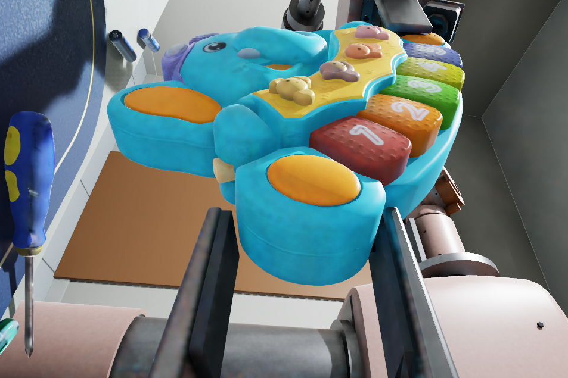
**Question:** if the hand moves 8 in straight ahead, does it still fall short of the battery located at (130, 54)
Write 1 for yes and 0 for no.
**Answer:** 1

**Question:** Tell me the sideways offset of the battery located at (130, 54) relative to the end effector. Give it in inches.
**Answer:** left 7.8

